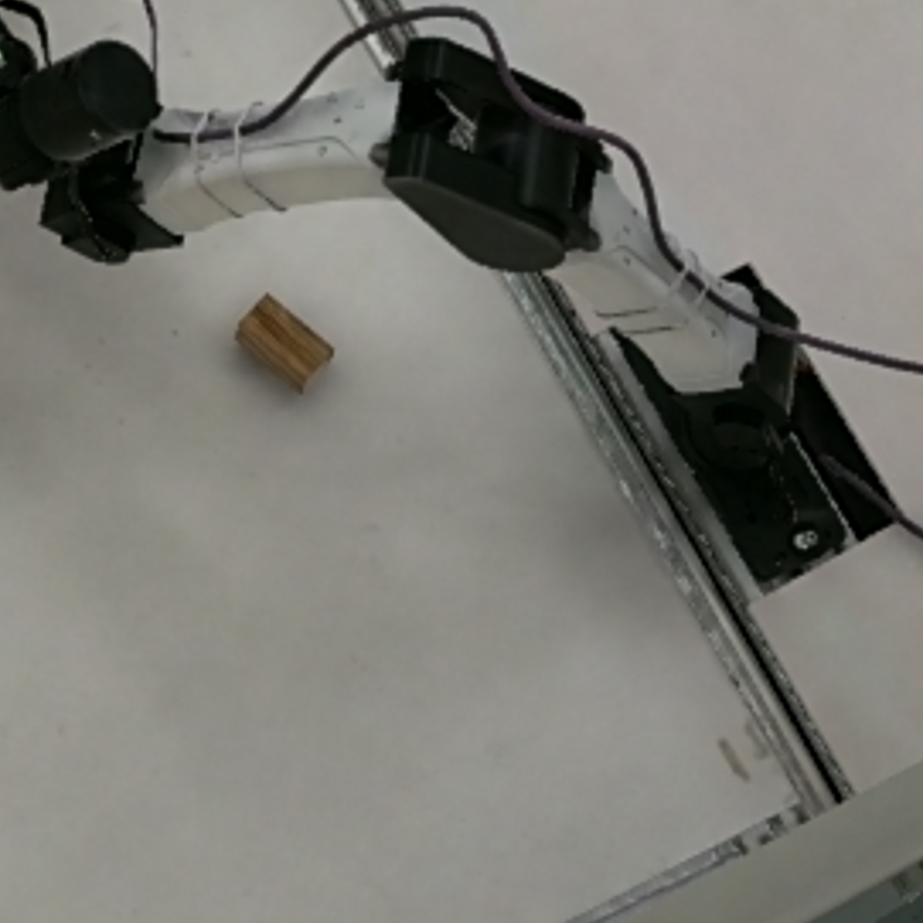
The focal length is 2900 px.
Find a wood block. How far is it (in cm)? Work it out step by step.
Location: (263, 325)
Endpoints: (249, 313), (319, 374)
Size in pixels = √((319 − 249)² + (374 − 313)²) = 93 px
Real size ≈ 6.1 cm
Depth = focal length × real size / size in pixels = 2900 × 6.1 / 93 = 190.2 cm
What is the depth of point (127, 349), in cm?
189.2
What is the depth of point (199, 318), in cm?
190.9
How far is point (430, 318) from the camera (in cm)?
193.6
